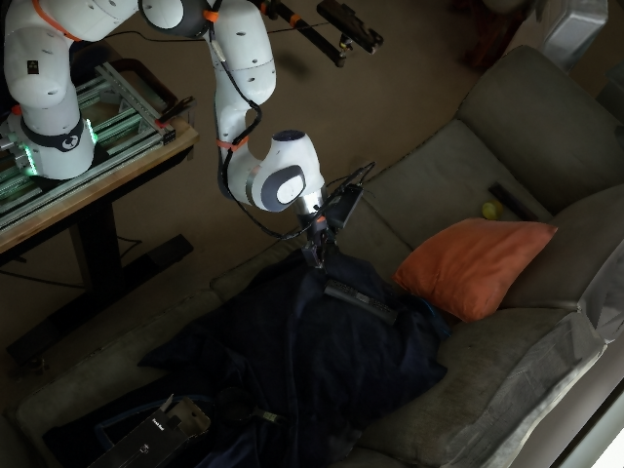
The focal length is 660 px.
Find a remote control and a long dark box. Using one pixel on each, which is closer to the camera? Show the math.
Remote control: pixel (343, 294), depth ≈ 158.5 cm
Long dark box: pixel (161, 432), depth ≈ 130.9 cm
Comparison: 130.9 < 158.5
Closer: long dark box
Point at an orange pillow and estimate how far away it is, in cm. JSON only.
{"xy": [451, 266], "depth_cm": 177.7}
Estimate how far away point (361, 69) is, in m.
2.976
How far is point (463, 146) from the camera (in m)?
2.235
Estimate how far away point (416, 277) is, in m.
1.781
